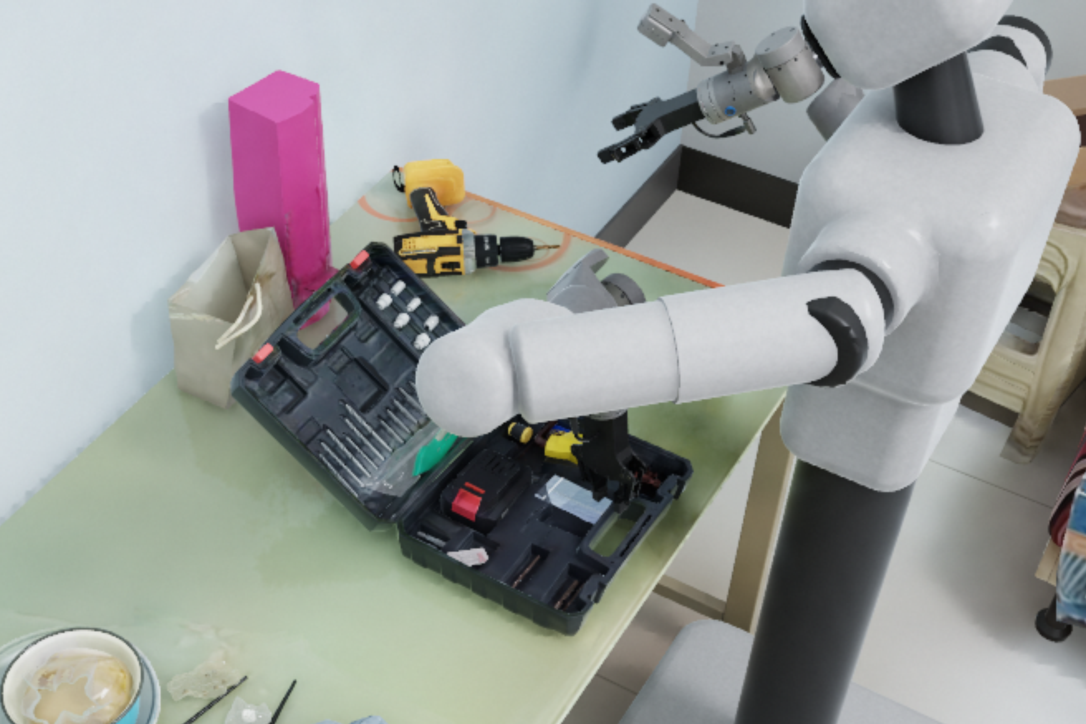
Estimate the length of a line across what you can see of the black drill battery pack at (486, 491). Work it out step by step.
Actual size ≈ 7.3 cm
Opposite edges: (461, 470), (509, 510)
Size in the image = √((509 - 461)² + (510 - 470)²) = 62 px
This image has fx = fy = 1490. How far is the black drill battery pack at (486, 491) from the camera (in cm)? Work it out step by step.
Distance = focal length · actual size / size in the image = 1490 · 7.3 / 62 = 175.4 cm
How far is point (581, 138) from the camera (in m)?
2.94
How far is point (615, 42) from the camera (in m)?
2.89
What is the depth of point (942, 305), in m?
1.29
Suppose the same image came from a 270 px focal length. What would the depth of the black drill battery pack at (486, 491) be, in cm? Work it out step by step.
Distance = focal length · actual size / size in the image = 270 · 7.3 / 62 = 31.8 cm
